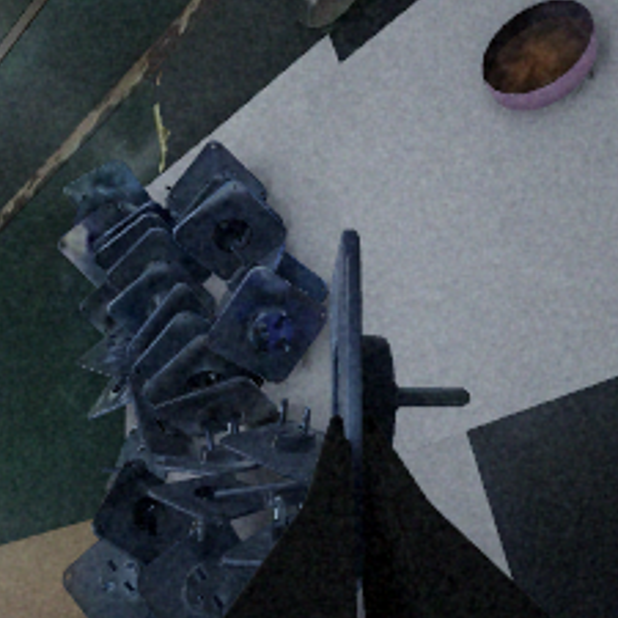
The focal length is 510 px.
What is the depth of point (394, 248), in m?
0.34
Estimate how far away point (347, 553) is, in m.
0.06
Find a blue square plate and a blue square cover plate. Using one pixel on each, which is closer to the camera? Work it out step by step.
Blue square plate: at (355, 372), depth: about 8.8 cm
Blue square cover plate: at (276, 333), depth: about 33.3 cm
Comparison: 8.8 < 33.3
Answer: blue square plate
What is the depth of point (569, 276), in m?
0.27
